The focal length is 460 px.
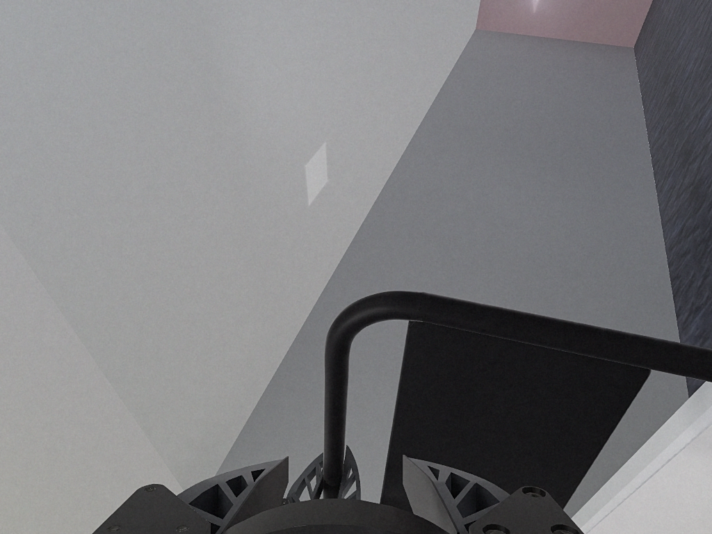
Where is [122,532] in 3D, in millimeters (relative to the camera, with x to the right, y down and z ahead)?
(-51, 58, 101)

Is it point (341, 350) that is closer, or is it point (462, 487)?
point (462, 487)

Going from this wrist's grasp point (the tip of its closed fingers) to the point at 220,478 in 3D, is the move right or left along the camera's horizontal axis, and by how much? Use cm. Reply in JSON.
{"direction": "left", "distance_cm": 4.0}

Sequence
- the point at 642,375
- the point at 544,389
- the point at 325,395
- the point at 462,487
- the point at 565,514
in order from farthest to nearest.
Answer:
the point at 325,395
the point at 544,389
the point at 642,375
the point at 462,487
the point at 565,514

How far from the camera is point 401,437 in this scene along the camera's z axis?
32.6 cm

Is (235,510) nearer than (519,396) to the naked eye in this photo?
Yes

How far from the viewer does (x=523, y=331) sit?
24.4cm

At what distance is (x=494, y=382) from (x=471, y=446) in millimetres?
67

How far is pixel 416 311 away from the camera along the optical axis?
0.255m

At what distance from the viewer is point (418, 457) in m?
0.335

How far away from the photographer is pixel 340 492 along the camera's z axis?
0.379 metres

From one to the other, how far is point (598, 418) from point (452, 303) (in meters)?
0.112

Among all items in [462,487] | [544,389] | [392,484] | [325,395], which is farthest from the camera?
[392,484]

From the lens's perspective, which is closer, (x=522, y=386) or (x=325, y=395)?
(x=522, y=386)

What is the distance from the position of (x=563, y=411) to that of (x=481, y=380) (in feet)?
0.167

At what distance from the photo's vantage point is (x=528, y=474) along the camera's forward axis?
12.36 inches

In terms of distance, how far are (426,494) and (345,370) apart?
0.526 feet

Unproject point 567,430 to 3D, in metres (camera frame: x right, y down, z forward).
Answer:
(0.128, 0.099, 0.280)

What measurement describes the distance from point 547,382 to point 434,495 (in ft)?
0.498

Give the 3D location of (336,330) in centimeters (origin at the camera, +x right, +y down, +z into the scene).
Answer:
(-1.2, 3.9, 28.1)

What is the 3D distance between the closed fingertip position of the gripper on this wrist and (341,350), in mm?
109

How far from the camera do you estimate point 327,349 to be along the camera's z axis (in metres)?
0.293

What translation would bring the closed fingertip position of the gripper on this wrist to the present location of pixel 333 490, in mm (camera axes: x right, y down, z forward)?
(-15, 116, 208)

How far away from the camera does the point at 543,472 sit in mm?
309

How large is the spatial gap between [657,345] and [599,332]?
0.028 metres

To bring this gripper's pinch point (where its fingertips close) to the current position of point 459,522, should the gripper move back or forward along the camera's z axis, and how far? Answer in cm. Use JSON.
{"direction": "back", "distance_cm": 6.2}

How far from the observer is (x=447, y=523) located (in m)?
0.123
